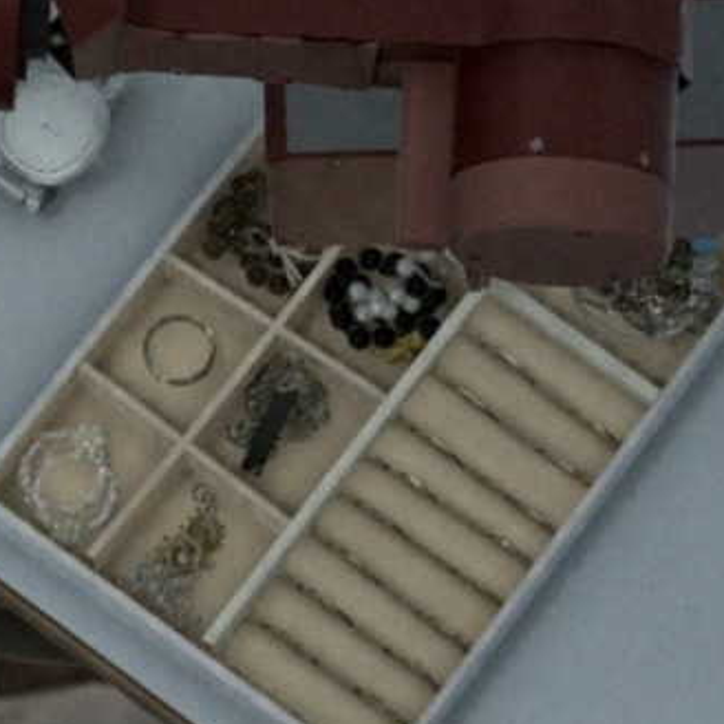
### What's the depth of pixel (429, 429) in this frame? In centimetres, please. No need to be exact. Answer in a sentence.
The depth is 161 centimetres.

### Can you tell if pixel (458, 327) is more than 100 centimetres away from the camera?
Yes

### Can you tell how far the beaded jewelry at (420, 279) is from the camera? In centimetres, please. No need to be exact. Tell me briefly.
About 162 centimetres from the camera.

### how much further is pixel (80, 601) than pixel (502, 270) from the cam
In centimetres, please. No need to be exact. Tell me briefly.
Estimated 32 centimetres.

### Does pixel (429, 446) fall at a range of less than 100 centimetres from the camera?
No

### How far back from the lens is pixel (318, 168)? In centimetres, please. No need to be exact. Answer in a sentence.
Its depth is about 144 centimetres.

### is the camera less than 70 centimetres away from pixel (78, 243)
No

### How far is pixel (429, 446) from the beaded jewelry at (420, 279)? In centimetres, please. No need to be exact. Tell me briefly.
Estimated: 5 centimetres.

